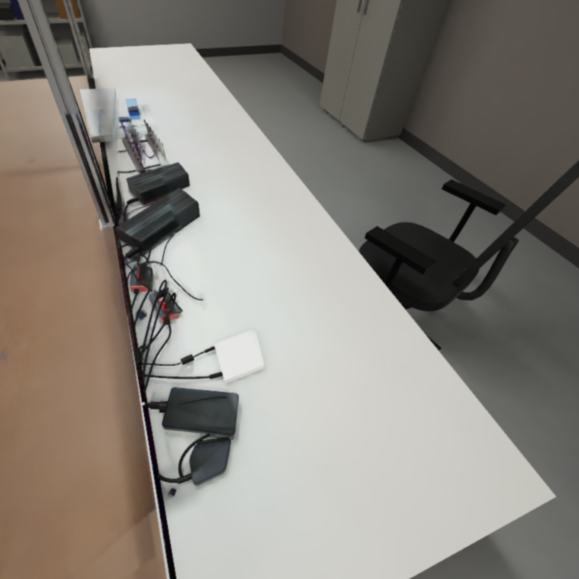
> The white square box at (246, 355) is how far from the surface at (23, 466)? Report lengths in inches. No need to be exact.
20 in
> Find the depth of the power supply at (145, 187). Report lengths in inches. No need to be exact.
49 in
> depth of the white square box at (246, 355)
Report lengths in inches. No need to be exact.
33 in
> Does the surface at (23, 466) fall at a range of less than 36 in from the camera? Return a boolean.
true
> What depth would a depth sensor at the camera report for the grey adapter at (211, 456)? Report lengths in inches. No need to be exact.
26 in
> Find the distance between the big adapter at (218, 411) and the camera. Report lengths in inches. No need to be exact.
28 in
> depth of the surface at (1, 222)
Report lengths in inches. No need to be exact.
43 in
> What's the range from the camera to the surface at (436, 278)? Report lengths in inches. No need to be exact.
61 in
